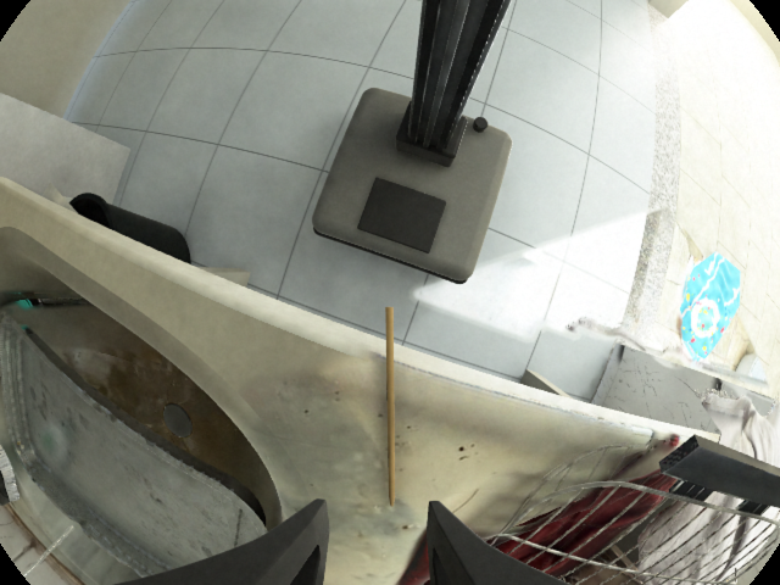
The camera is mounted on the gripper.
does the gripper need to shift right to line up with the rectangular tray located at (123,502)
no
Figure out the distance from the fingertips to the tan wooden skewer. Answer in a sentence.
From the fingertips, the distance to the tan wooden skewer comes to 6.9 cm.
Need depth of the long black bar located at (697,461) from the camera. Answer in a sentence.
From the viewpoint of this photo, the long black bar is 8.7 cm away.
